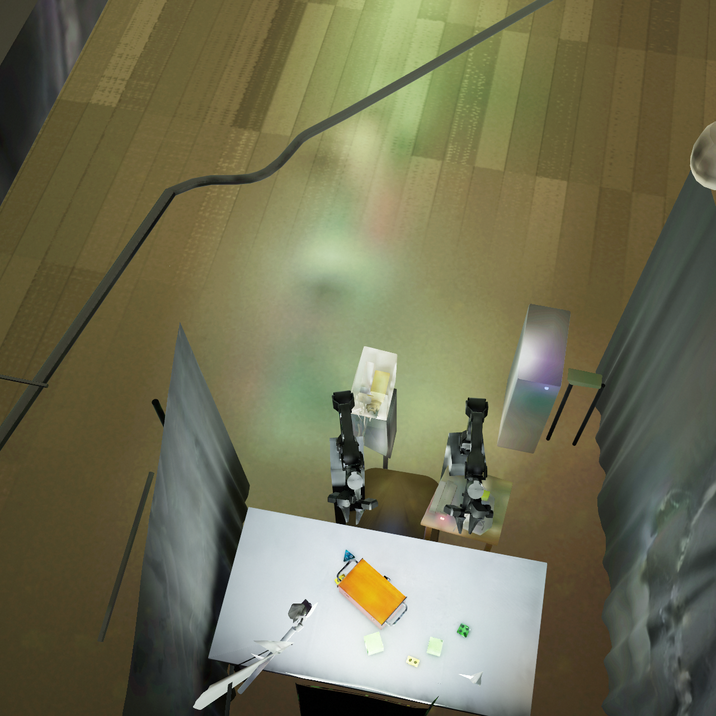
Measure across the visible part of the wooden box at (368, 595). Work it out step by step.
Actual size ≈ 16.2 cm
Edge pixels: (357, 608), (386, 576)
Size in pixels = sqrt((386 - 357)^2 + (608 - 576)^2) = 43 px
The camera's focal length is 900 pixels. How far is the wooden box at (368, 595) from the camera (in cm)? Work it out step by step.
Depth = focal length * actual size / size in pixels = 900 * 16.2 / 43 = 339.1 cm
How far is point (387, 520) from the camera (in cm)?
414.8
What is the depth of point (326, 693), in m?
3.177
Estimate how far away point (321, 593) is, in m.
3.466
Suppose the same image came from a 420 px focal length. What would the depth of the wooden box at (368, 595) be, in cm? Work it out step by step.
Depth = focal length * actual size / size in pixels = 420 * 16.2 / 43 = 158.2 cm
